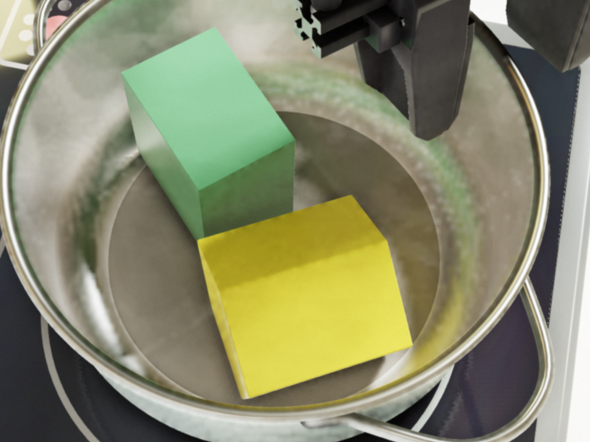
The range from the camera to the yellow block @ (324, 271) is 24.5cm.
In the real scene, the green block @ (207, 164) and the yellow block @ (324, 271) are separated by 3.8cm, point to point.
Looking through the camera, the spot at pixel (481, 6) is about 33.3cm away.
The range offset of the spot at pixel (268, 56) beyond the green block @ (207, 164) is 4.8cm.
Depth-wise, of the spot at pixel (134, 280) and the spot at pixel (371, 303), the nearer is the spot at pixel (371, 303).
